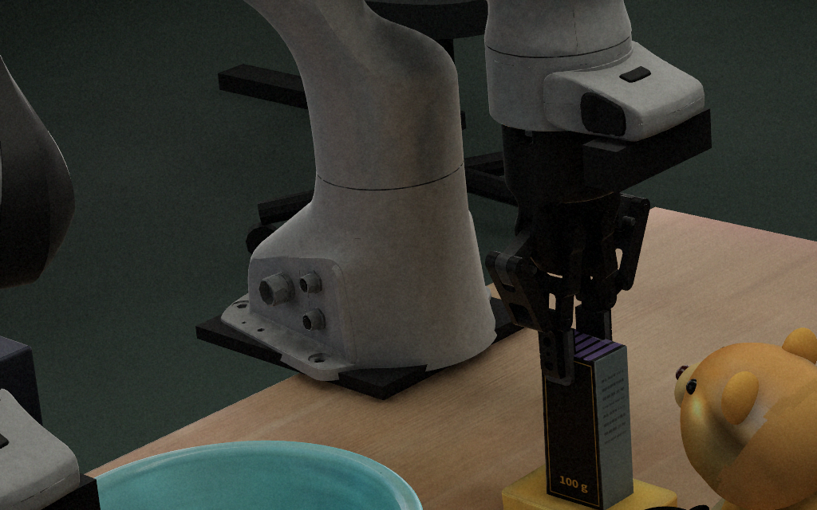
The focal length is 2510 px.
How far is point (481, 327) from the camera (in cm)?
188.1
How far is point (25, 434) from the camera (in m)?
1.166
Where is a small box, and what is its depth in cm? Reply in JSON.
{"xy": [578, 437], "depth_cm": 157.6}
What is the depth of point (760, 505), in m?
1.390
